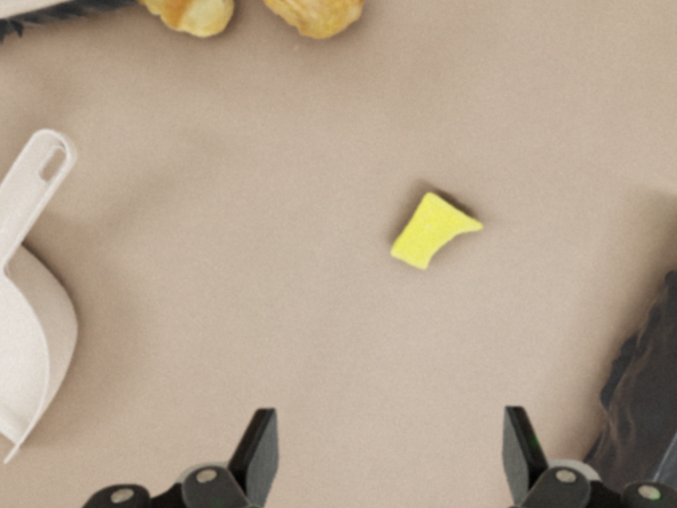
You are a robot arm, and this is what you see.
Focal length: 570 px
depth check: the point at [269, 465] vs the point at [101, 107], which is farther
the point at [101, 107]
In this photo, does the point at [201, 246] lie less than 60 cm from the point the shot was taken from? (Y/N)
Y
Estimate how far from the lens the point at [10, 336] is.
53.9 cm
